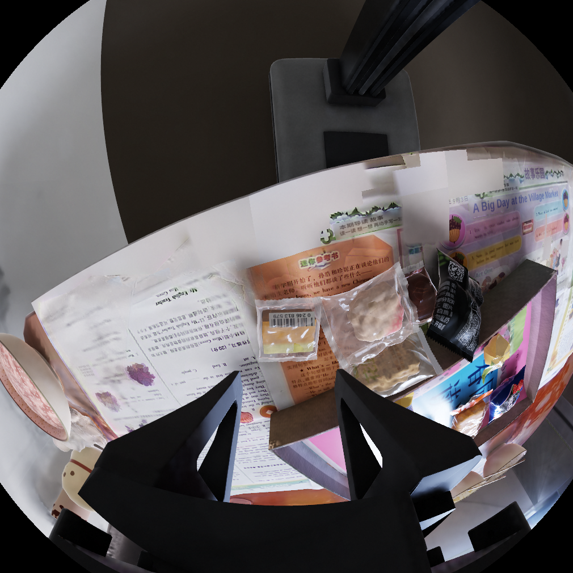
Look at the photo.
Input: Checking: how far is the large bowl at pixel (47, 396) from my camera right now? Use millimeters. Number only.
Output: 150
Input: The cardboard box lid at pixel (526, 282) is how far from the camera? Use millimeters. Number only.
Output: 136
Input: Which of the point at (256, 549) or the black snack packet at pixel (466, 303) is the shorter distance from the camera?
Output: point at (256, 549)
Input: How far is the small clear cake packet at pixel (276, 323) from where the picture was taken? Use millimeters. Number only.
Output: 140
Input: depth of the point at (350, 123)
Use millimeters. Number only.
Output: 571
